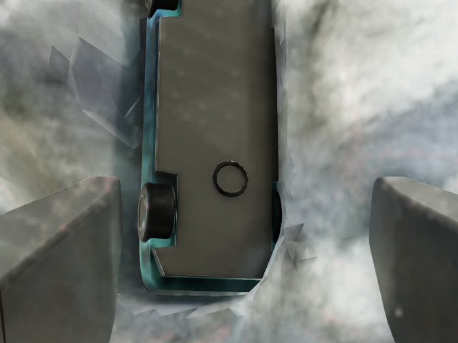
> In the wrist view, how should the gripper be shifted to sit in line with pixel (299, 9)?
That's 1.1 centimetres to the right and 2.4 centimetres up.
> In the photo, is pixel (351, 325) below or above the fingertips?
In the photo, pixel (351, 325) is below the fingertips.
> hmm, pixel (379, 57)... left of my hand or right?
Right for pixel (379, 57).
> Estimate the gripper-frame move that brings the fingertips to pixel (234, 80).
0.0 centimetres to the left, 1.2 centimetres up and 3.4 centimetres forward in the hand's frame.
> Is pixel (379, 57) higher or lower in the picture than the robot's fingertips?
In the picture, pixel (379, 57) appears higher than the robot's fingertips.
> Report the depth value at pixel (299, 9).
Somewhere near 13.9 centimetres.
